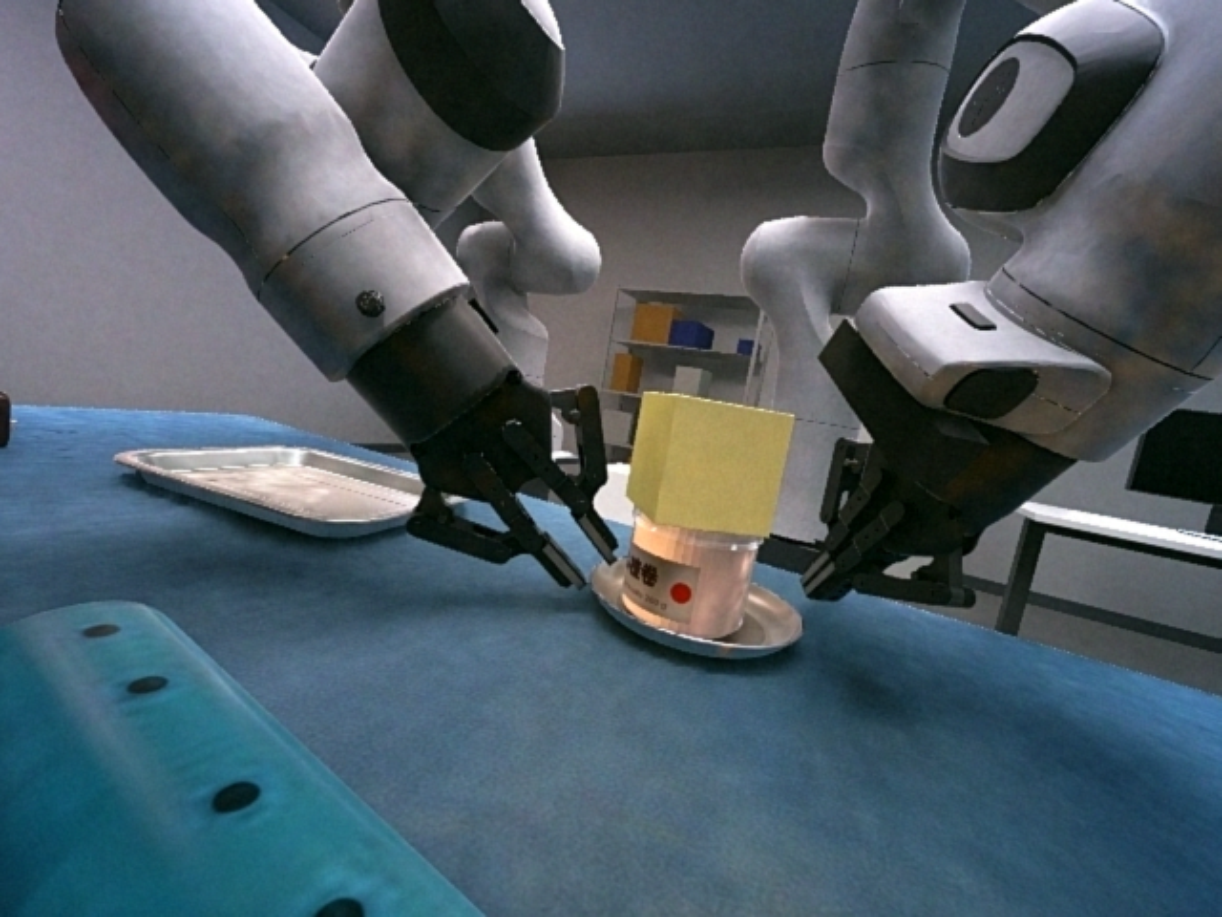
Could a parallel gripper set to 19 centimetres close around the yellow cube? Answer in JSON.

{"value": true}

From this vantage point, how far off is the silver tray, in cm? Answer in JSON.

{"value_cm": 43.0}

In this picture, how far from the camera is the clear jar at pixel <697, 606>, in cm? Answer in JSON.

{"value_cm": 29.1}

